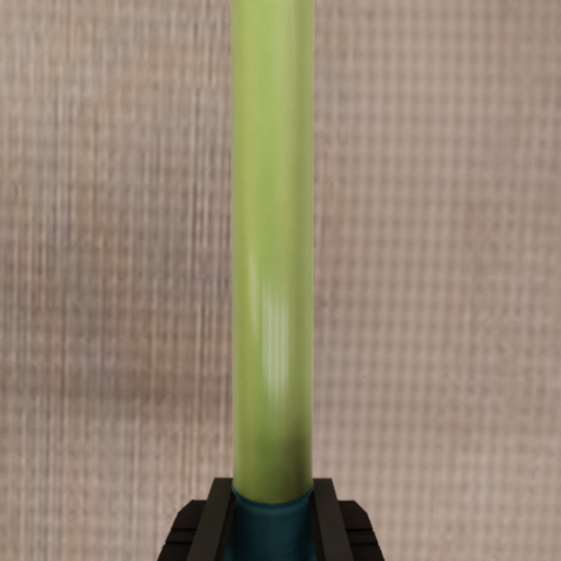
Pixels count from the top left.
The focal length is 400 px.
<question>How far are point (388, 8) and point (354, 185) from each other, in centimeters? Number only.</question>
<answer>9.9</answer>
<question>How far are point (127, 379) and point (70, 548) from each other, in centimeters? Number only.</question>
<answer>10.5</answer>
<question>How far are point (333, 76) and point (156, 243) from each other, in centimeters? Number only.</question>
<answer>13.6</answer>
